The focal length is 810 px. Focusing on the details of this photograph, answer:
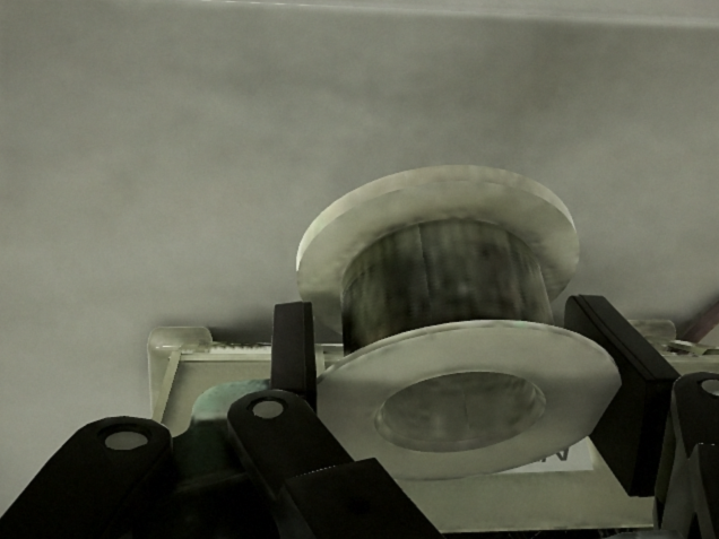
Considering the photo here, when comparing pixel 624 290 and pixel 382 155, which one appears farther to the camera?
pixel 624 290

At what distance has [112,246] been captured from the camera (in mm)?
250

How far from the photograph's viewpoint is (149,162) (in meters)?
0.221

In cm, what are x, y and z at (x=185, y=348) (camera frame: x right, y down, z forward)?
(-5.6, 2.5, 26.0)

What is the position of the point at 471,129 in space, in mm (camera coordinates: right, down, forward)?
(31, -38, 222)

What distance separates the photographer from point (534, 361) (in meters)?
0.125

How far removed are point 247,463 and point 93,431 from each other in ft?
0.067

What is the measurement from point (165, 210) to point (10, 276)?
2.35 inches

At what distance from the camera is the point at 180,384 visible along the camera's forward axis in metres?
0.221

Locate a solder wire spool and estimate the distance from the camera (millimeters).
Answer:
(466, 306), 128 millimeters

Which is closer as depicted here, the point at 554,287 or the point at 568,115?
the point at 554,287

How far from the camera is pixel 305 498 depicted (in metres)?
0.086

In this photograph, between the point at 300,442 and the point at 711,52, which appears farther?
the point at 711,52

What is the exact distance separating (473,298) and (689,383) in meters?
0.034

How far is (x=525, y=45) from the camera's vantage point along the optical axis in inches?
7.90

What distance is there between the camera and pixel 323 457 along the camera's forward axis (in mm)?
101

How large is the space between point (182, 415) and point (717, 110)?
16.8 cm

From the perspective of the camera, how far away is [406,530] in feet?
0.267
